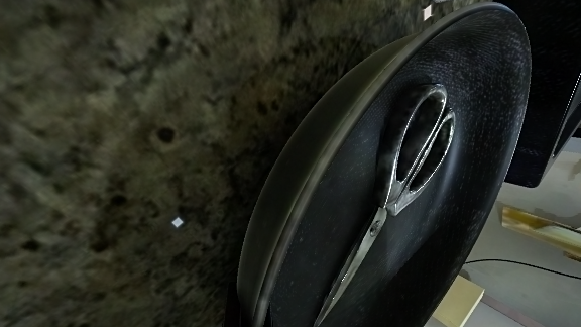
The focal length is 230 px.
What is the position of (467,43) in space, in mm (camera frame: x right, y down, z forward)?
(99, -70, 157)

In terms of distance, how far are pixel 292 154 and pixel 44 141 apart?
0.267ft

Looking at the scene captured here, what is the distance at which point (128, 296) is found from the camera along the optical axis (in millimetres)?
84

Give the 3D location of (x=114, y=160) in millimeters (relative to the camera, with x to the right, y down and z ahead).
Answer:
(-63, -1, 69)

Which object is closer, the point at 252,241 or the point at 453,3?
the point at 252,241

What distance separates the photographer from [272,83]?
4.10 inches

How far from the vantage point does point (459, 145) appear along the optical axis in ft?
0.81

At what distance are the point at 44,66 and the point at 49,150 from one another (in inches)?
0.96

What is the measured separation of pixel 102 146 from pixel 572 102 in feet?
1.17

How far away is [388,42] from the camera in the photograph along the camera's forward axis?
0.497 feet

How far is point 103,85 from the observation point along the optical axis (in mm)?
62

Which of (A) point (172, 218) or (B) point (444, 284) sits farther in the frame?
(B) point (444, 284)

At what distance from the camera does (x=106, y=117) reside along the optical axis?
0.212ft

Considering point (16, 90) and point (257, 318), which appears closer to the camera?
point (16, 90)

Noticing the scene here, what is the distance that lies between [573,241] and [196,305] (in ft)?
6.63

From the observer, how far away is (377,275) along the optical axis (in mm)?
246

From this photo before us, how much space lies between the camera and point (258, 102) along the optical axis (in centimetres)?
10.2
